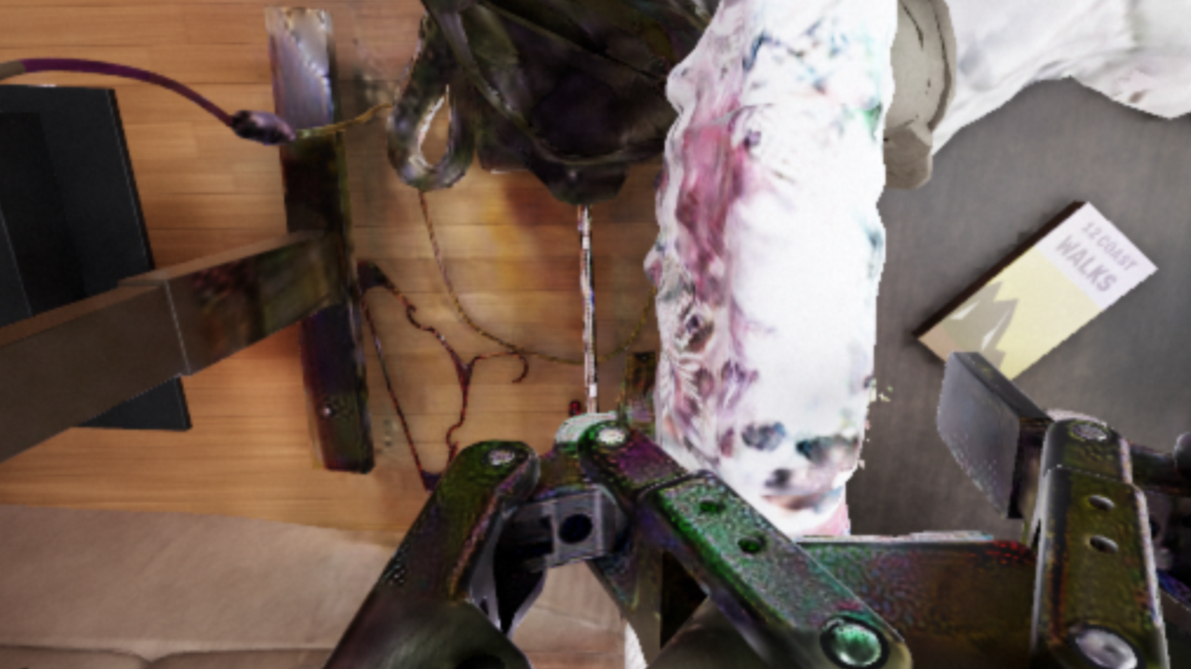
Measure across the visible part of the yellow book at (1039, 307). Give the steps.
True span ≈ 9.0 cm
Opposite edges: (1000, 259), (1063, 337)
Span in the image = √((1063 - 1000)² + (337 - 259)²) = 100 px
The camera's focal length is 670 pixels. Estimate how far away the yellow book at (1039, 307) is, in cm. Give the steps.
Distance = focal length × true span / span in the image = 670 × 9.0 / 100 = 60.3 cm
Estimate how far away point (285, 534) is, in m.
1.135
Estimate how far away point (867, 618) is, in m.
0.071
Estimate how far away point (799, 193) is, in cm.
15.7
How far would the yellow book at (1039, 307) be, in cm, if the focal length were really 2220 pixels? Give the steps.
Distance = focal length × true span / span in the image = 2220 × 9.0 / 100 = 199.8 cm
